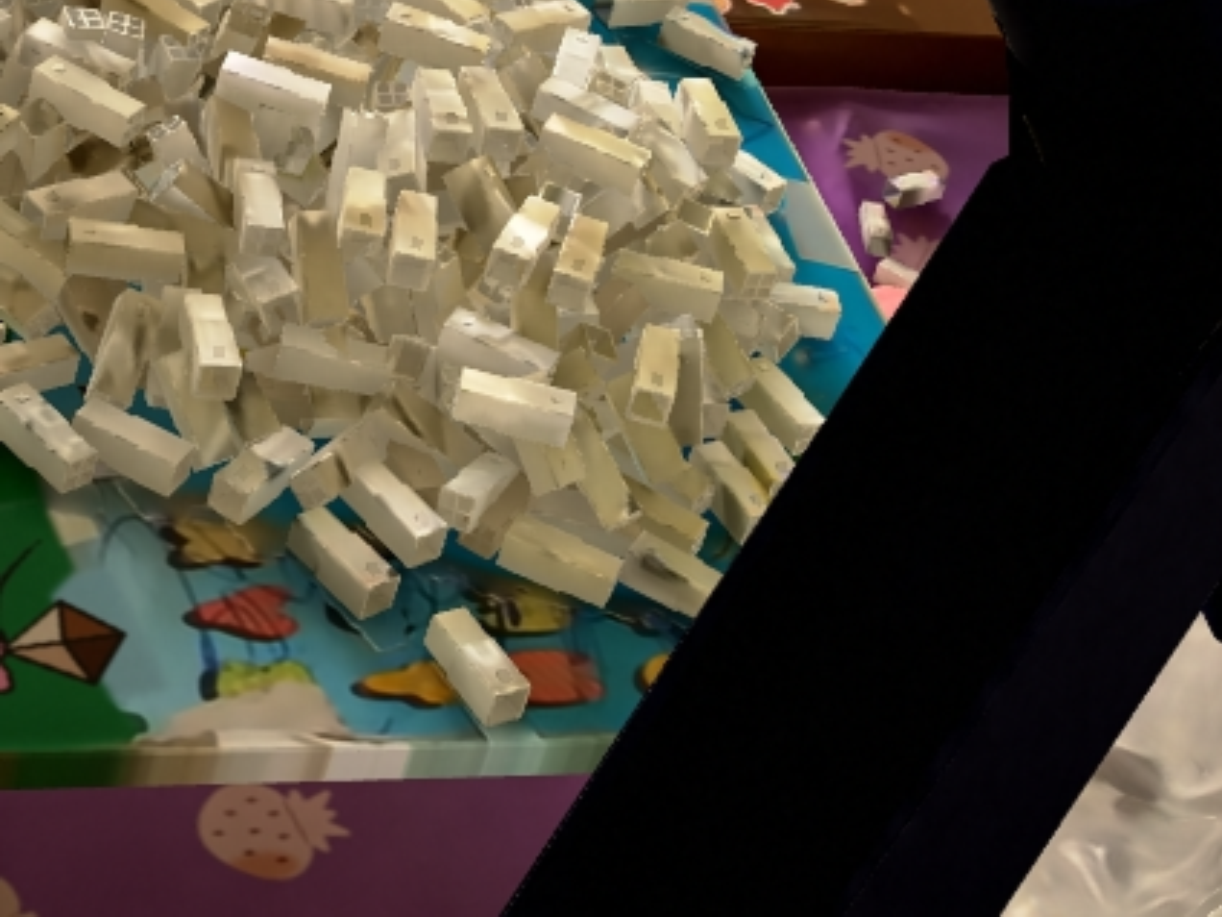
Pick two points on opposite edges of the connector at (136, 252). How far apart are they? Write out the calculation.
Real size ≈ 2.7 cm
Opposite edges: (63, 244), (183, 258)
Apparent size = √((183 − 63)² + (258 − 244)²) = 121 px
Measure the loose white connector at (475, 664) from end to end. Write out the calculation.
Real size ≈ 2.8 cm
Opposite edges: (437, 614), (516, 717)
Apparent size = √((516 − 437)² + (717 − 614)²) = 130 px
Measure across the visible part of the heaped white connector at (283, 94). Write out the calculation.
Real size ≈ 2.6 cm
Opposite edges: (219, 75), (325, 108)
Apparent size = √((325 − 219)² + (108 − 75)²) = 111 px
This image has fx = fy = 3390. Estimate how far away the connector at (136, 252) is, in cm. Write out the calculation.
Depth = focal length × real size / apparent size = 3390 × 2.7 / 121 = 75.6 cm
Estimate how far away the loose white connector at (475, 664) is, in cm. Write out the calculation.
Depth = focal length × real size / apparent size = 3390 × 2.8 / 130 = 73.0 cm
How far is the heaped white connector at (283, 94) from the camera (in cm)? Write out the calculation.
Depth = focal length × real size / apparent size = 3390 × 2.6 / 111 = 79.4 cm
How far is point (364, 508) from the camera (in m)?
0.758
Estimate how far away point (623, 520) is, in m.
0.763
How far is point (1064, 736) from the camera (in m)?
0.347
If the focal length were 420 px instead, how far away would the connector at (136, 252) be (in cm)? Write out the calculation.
Depth = focal length × real size / apparent size = 420 × 2.7 / 121 = 9.4 cm
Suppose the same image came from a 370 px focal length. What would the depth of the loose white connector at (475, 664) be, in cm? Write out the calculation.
Depth = focal length × real size / apparent size = 370 × 2.8 / 130 = 8.0 cm
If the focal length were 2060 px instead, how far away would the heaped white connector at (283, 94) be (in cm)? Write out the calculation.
Depth = focal length × real size / apparent size = 2060 × 2.6 / 111 = 48.3 cm
